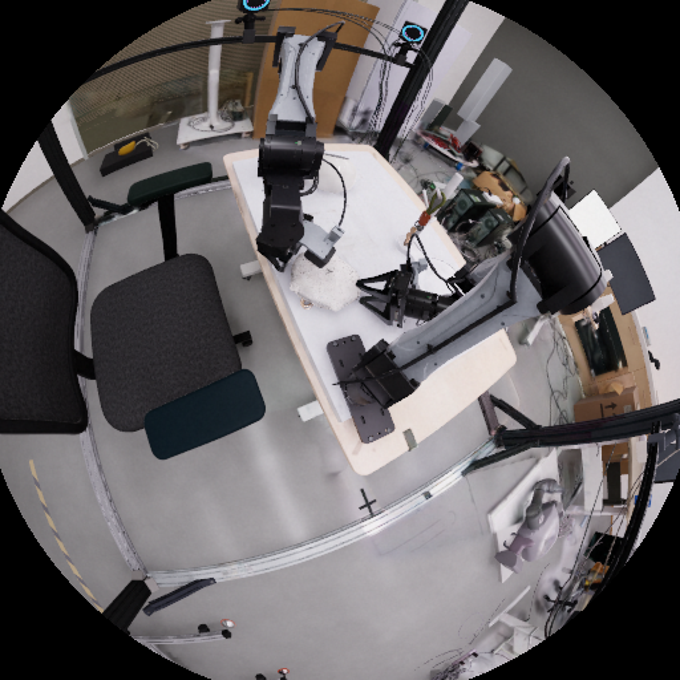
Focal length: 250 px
Q: Would the spot at pixel (326, 307) be farther from the viewpoint than the spot at pixel (575, 278)?
A: Yes.
Q: What's the camera's distance to the office chair at pixel (145, 368)? Reply in plain English.
A: It's 53 cm away.
Q: Can you tell me which is farther away, the spot at pixel (306, 84) or the spot at pixel (338, 161)? Reply in plain English.
A: Looks like the spot at pixel (338, 161).
Q: Depth comparison between the spot at pixel (335, 368) and the spot at pixel (594, 263): which is farther? Reply in plain English.
A: I'd go with the spot at pixel (335, 368).
Q: is the spot at pixel (179, 426) further away than 44 cm from cam
A: No.
